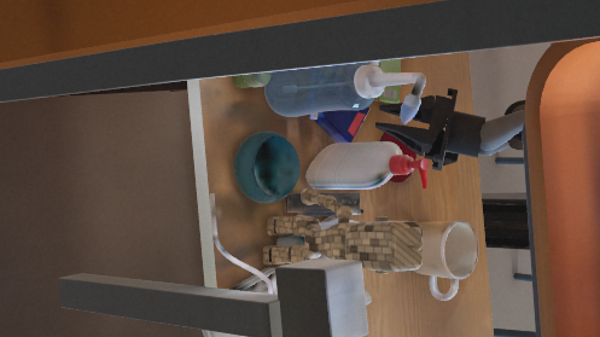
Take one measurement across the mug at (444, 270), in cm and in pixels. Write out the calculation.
Real size ≈ 12.3 cm
Endpoints: (441, 300), (451, 221)
Size in the image = √((451 − 441)² + (300 − 221)²) = 80 px
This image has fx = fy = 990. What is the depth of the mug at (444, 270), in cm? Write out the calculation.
Depth = focal length × real size ÷ size in the image = 990 × 12.3 ÷ 80 = 152.2 cm
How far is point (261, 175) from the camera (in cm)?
125.6
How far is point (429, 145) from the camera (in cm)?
133.4
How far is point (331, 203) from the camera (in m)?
1.237
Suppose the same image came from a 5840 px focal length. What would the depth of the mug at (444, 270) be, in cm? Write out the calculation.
Depth = focal length × real size ÷ size in the image = 5840 × 12.3 ÷ 80 = 897.9 cm
